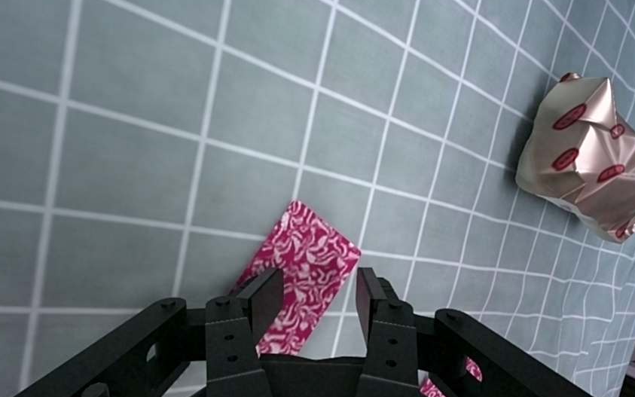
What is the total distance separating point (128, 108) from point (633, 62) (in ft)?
1.403

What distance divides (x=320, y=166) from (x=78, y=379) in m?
0.125

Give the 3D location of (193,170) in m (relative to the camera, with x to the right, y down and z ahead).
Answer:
(-0.054, -0.011, 0.131)

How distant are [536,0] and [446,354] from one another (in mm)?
252

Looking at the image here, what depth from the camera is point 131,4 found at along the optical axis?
0.115 metres

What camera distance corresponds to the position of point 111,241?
11.9 centimetres

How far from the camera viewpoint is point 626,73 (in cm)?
31.1

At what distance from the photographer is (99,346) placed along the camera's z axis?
0.263ft

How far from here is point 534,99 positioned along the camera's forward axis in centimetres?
24.6

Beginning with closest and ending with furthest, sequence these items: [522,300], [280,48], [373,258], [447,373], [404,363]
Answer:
1. [404,363]
2. [447,373]
3. [280,48]
4. [373,258]
5. [522,300]

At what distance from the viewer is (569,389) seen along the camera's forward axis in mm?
71

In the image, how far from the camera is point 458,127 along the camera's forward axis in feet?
0.685

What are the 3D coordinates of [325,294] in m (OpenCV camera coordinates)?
(0.004, 0.056, 0.170)

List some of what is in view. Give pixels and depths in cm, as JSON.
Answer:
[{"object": "gold foil bag", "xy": [577, 141], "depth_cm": 21.2}]

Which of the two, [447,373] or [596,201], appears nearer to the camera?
[447,373]

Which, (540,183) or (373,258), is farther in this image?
(540,183)

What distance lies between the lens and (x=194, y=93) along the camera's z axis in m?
0.129

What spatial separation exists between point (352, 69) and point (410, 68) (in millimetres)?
39
